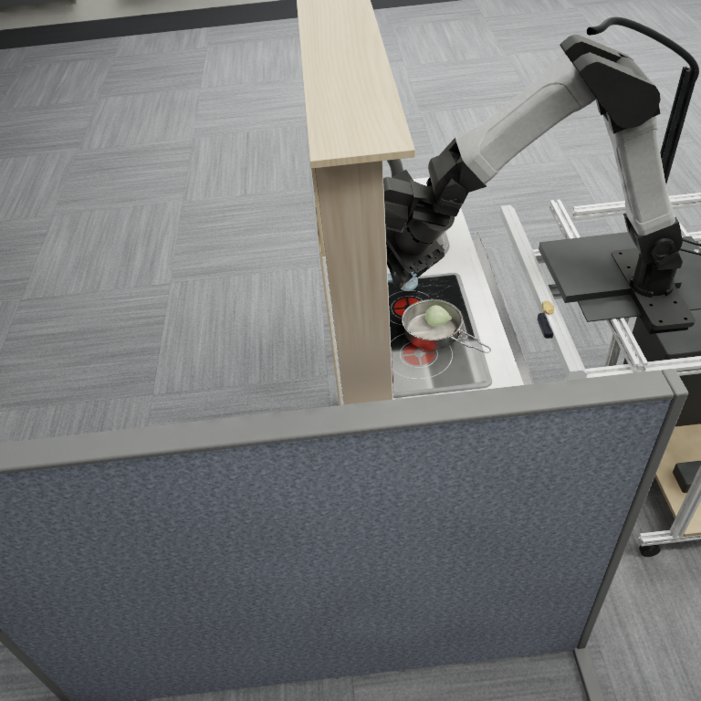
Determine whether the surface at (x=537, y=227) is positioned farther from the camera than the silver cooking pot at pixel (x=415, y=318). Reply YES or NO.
YES.

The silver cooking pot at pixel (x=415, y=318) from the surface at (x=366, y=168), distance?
44.9 centimetres.

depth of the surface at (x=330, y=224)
82.6 centimetres.

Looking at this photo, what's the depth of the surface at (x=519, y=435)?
88.9 centimetres.

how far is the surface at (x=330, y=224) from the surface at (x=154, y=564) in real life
57.4 centimetres.

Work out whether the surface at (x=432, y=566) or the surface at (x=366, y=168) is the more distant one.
The surface at (x=432, y=566).

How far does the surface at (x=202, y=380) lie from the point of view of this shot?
201.9 centimetres.

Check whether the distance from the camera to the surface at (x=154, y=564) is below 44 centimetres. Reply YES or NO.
NO.

